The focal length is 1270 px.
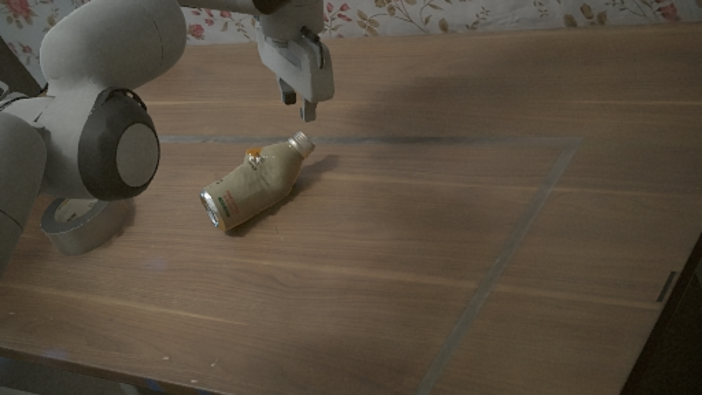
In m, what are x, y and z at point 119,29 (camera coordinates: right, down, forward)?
(-0.251, -0.183, 1.381)

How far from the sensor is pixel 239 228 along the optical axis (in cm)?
181.8

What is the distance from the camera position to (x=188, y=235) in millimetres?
1861

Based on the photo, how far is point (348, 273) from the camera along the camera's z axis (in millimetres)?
1625

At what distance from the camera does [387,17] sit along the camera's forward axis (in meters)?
2.07

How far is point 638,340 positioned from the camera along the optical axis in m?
1.32

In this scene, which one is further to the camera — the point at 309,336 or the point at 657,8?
the point at 657,8

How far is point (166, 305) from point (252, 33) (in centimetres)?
68.8

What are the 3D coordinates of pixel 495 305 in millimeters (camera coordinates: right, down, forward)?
(166, 124, 1461)

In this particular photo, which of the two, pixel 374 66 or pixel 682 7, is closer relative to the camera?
pixel 682 7

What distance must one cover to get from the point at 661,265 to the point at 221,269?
2.076ft

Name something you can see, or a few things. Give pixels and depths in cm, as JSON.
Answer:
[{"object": "bottle", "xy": [257, 194], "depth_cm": 179.6}]

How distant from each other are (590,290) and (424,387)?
0.703 feet

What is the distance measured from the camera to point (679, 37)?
1.72m

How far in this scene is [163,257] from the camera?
6.048ft

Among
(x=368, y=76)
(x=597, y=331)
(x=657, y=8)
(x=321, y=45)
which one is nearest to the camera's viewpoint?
(x=597, y=331)

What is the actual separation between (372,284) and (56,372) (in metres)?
1.95

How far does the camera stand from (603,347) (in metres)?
1.34
